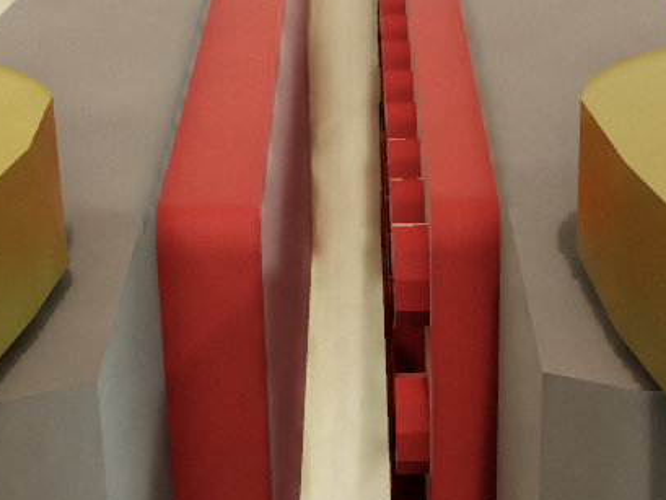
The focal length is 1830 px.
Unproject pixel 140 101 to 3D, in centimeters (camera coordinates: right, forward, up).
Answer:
(-0.6, 5.9, 0.5)

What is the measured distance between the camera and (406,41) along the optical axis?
0.073 meters

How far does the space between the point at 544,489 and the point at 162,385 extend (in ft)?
0.050

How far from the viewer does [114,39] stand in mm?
65

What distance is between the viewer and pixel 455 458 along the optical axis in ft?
0.181

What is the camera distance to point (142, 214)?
0.166ft

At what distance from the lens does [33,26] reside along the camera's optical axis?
6.7cm

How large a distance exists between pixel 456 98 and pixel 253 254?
0.040 feet

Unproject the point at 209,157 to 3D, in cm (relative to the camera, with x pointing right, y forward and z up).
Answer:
(-0.4, 5.7, 0.3)

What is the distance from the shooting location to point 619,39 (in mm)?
64

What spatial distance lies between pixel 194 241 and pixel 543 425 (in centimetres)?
1.5

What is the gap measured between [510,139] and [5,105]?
0.056 ft

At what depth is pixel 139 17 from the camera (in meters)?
0.068

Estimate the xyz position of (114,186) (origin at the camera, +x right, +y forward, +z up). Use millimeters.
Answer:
(-6, 52, 2)

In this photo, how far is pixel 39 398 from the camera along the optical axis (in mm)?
40

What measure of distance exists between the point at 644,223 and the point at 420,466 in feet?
0.067

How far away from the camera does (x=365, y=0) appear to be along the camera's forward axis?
99 millimetres
